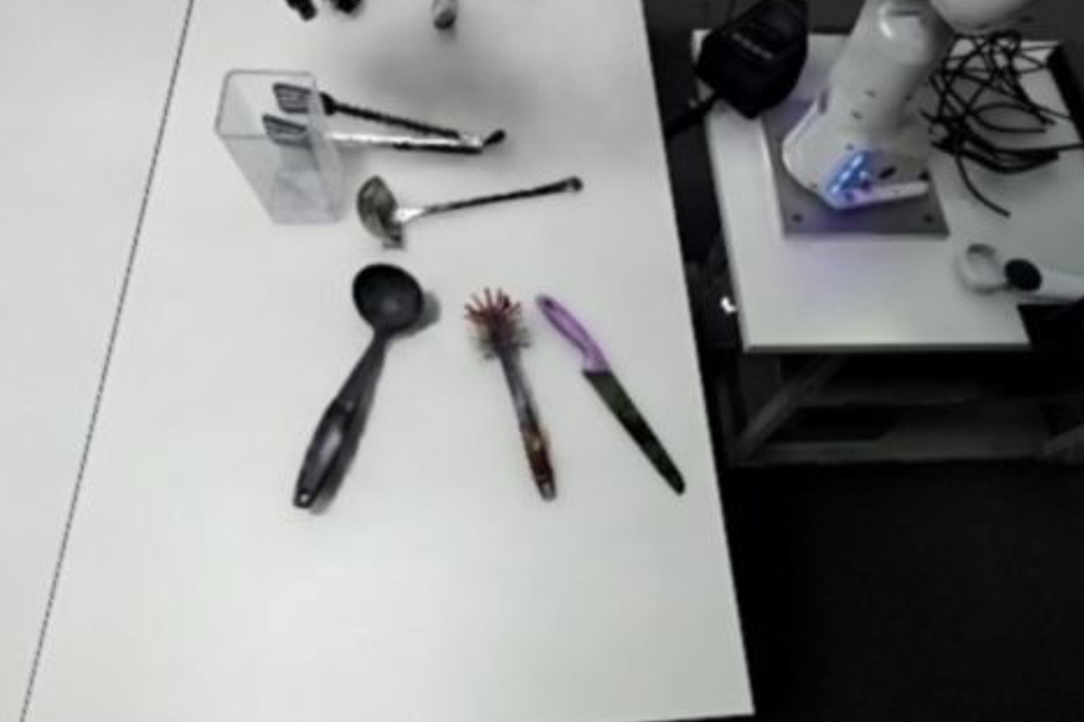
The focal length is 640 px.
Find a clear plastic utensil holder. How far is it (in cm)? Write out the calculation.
Location: (302, 186)
Endpoints: (278, 69), (278, 222)
Size in the image = 222 − 69 = 153 px
Actual size ≈ 19.0 cm
Depth = focal length × actual size ÷ size in the image = 640 × 19.0 ÷ 153 = 79.5 cm
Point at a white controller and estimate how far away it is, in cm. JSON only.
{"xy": [1052, 289], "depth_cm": 91.0}
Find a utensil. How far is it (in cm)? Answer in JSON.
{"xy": [377, 198], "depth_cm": 89.3}
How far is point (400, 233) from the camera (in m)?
0.905
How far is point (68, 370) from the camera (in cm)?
79.0
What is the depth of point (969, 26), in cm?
64.3
